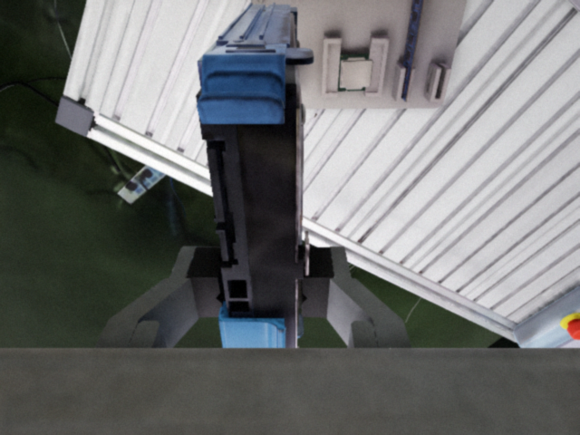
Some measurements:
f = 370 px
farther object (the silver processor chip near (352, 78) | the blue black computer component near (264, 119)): the silver processor chip
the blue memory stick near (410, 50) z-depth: 36 cm
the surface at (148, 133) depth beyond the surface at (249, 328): 34 cm
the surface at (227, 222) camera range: 10 cm
